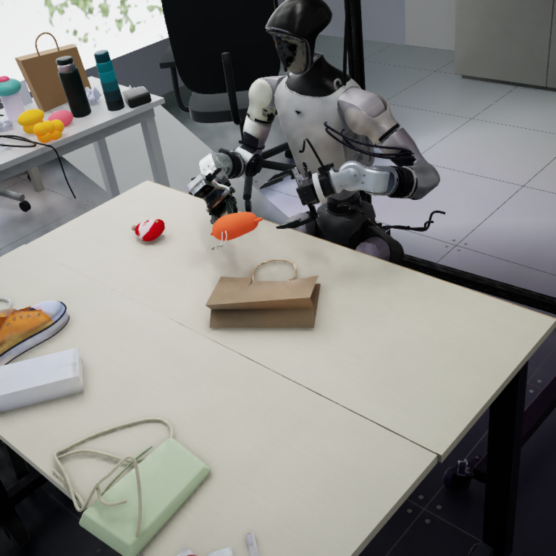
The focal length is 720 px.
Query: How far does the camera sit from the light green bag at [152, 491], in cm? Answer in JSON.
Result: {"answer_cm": 108}
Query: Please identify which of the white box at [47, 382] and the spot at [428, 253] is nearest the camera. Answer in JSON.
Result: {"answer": "white box at [47, 382]"}
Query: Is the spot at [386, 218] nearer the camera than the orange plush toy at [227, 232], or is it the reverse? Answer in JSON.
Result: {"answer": "orange plush toy at [227, 232]"}
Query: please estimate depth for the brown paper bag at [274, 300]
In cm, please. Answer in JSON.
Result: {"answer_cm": 138}
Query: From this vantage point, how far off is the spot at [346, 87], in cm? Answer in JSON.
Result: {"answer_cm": 159}
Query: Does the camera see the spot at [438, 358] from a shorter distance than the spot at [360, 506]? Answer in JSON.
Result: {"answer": false}
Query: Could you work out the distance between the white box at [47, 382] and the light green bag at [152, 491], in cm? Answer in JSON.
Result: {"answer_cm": 34}
